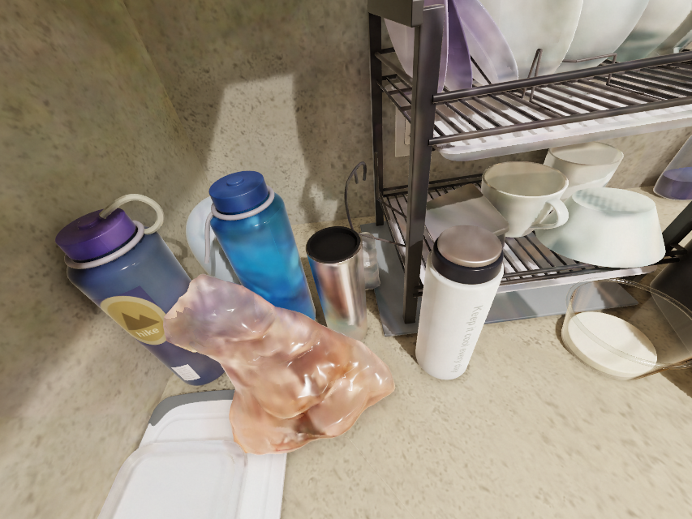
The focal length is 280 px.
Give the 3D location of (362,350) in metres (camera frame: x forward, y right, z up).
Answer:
(0.380, 0.020, -0.122)

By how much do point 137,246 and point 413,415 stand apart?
38.6 cm

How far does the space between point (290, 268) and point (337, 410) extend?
18.7 centimetres

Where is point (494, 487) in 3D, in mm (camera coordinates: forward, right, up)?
(317, 160, -249)

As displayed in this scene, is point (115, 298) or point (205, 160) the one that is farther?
point (205, 160)

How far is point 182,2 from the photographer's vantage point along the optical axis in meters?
0.426

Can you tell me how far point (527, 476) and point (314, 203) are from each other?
1.924 ft

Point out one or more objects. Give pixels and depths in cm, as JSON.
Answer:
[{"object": "pink plastic bag", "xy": [325, 376], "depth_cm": 35.5}, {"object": "dark blue water bottle", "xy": [94, 255], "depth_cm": 26.0}, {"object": "dish rack", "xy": [426, 36], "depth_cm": 21.4}, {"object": "bowl", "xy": [603, 238], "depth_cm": 39.2}, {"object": "clear tub", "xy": [633, 349], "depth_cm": 39.6}, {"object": "white thermos bottle", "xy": [440, 331], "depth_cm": 33.2}]

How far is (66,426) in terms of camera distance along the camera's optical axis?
0.929 feet

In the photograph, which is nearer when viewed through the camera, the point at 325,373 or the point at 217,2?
the point at 325,373

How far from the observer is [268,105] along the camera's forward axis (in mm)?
530

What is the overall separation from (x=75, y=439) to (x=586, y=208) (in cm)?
68.2

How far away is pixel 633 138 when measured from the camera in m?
0.605

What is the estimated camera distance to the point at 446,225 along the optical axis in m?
0.446

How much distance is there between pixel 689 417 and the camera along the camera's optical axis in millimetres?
351

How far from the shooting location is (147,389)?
0.395 meters

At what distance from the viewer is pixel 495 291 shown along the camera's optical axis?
11.34 inches

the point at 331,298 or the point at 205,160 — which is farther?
the point at 205,160
